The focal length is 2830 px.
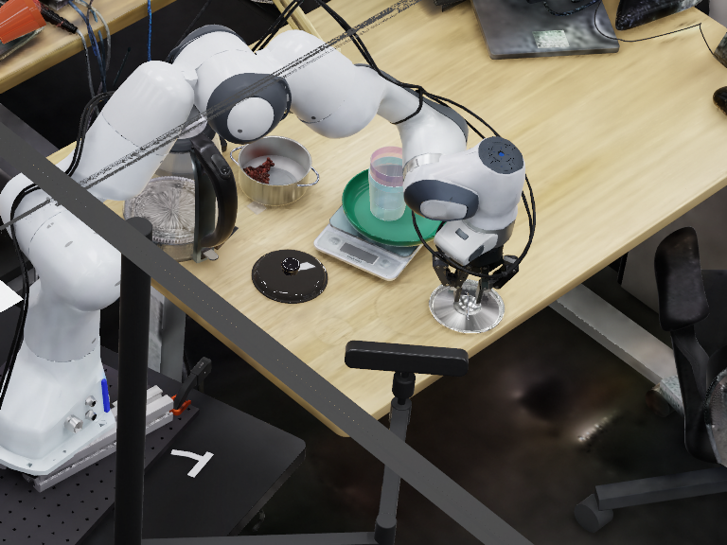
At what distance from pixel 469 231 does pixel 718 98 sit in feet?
2.644

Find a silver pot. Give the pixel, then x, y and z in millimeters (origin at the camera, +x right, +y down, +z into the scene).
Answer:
(283, 149), at (-131, -203, 4644)

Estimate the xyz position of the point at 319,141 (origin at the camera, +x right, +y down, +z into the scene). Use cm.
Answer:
(-7.3, -21.9, 471.5)

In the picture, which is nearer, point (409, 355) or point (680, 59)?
point (409, 355)

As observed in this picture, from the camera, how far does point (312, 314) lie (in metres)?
4.419

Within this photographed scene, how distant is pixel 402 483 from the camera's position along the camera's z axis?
17.193 feet

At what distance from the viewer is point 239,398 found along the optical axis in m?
5.357

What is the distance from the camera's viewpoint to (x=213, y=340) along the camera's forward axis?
5.463 metres

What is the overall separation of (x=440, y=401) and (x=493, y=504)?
271mm

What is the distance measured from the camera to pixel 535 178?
4697 millimetres

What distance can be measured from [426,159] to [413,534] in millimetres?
1176

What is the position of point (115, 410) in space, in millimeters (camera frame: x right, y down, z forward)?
(-372, 207, 4248)

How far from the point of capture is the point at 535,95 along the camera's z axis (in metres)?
4.852

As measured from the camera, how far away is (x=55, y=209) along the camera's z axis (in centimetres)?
398.7

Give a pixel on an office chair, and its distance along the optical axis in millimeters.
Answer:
[693,322], 4670 millimeters

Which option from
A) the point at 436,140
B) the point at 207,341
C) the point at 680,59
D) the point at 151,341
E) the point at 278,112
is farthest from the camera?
the point at 207,341

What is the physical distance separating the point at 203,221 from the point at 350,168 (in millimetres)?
353

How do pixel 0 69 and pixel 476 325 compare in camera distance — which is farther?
pixel 0 69

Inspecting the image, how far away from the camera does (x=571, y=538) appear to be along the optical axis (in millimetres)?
5179
